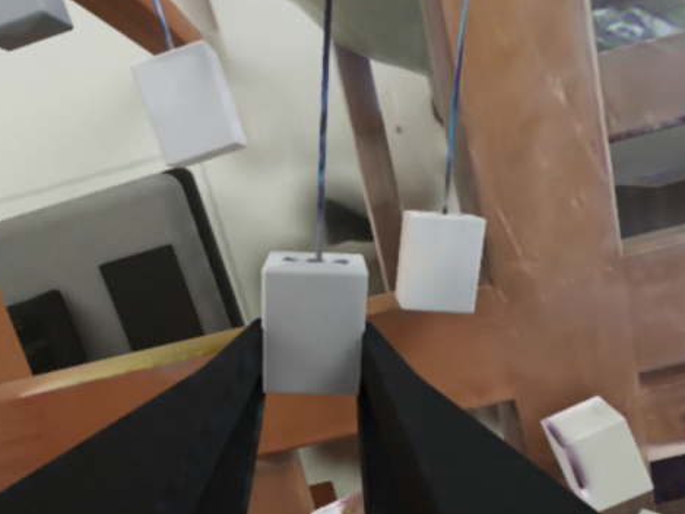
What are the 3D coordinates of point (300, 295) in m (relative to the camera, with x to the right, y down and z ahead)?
(-0.010, 0.009, 0.101)

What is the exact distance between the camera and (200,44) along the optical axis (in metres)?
0.131

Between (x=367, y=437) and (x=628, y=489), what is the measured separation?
12.7cm

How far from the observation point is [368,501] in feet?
0.299

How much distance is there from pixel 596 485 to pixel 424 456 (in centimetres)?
14.7

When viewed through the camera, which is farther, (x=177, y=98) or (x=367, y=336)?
(x=177, y=98)

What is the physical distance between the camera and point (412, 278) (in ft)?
0.481

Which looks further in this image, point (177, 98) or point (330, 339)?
point (177, 98)

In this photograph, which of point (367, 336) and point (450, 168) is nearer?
point (367, 336)

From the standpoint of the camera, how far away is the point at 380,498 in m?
0.091

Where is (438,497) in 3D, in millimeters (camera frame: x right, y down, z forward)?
(11, 27, 49)

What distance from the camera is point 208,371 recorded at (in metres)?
0.078

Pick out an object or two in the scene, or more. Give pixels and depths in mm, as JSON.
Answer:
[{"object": "blue wire", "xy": [322, 205], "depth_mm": 106}, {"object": "loose white block", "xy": [590, 437], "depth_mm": 159}]

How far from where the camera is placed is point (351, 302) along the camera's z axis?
102mm

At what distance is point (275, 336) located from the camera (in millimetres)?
104

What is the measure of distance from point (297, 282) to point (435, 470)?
5.6 cm

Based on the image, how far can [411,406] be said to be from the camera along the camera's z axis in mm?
69

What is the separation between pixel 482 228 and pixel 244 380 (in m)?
0.094
